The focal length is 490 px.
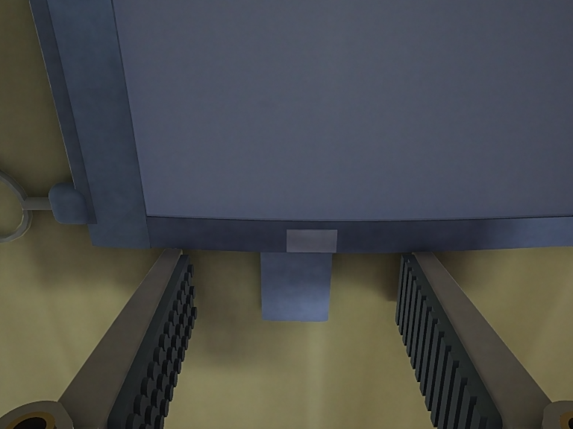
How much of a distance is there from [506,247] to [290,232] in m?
0.053

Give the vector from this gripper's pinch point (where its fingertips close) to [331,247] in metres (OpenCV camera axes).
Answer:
(0.008, -0.009, -0.010)

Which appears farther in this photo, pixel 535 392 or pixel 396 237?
pixel 396 237

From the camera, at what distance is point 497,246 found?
11.9cm

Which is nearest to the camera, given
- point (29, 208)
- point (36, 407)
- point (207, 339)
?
point (36, 407)

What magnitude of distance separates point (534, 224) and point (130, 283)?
10.2 centimetres

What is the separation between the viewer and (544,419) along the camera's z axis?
0.062 meters

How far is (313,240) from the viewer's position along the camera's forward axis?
0.381 feet

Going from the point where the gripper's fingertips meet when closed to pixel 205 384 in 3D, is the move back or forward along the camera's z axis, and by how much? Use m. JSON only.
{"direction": "forward", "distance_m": 0.026}

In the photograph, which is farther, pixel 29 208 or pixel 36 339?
pixel 36 339

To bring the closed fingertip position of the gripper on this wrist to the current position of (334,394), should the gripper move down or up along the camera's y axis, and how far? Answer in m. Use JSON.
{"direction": "down", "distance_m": 0.040}

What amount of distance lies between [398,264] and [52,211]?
8.5cm

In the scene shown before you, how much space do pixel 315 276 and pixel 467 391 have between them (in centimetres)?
5.2

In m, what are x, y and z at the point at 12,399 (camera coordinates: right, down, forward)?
(-0.088, 0.059, 0.157)

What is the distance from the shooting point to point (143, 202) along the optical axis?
11.3cm

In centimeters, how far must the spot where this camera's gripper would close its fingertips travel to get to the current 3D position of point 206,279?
2.4

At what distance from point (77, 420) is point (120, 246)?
0.183 feet

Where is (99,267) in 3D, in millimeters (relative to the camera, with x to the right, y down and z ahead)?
(-48, 14, 128)

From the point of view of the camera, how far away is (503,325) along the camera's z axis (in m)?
0.138

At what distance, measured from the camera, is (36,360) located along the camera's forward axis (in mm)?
147

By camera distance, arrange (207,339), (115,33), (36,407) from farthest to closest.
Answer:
1. (207,339)
2. (115,33)
3. (36,407)

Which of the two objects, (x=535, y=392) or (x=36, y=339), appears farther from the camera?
(x=36, y=339)

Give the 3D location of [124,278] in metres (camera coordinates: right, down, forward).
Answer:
(-0.042, 0.017, 0.130)

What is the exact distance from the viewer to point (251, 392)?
0.155 meters

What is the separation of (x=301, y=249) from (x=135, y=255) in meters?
0.043

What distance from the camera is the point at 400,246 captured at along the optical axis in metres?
0.118

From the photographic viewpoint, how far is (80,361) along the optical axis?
14.7 centimetres
